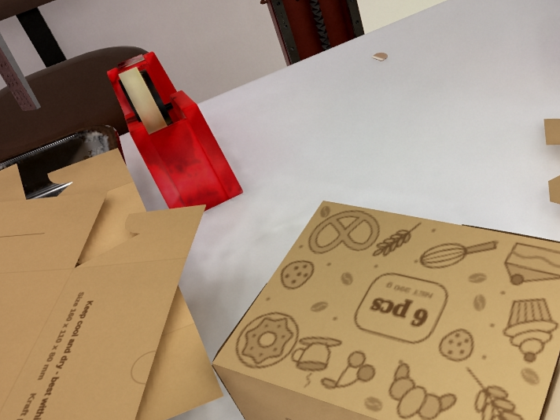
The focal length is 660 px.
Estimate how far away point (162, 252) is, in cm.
41.7
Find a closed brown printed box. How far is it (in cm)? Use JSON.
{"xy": [396, 374], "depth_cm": 31.1}
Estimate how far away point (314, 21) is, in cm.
112.7
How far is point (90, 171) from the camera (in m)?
0.514
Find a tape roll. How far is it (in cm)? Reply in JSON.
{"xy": [149, 95], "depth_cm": 52.4}
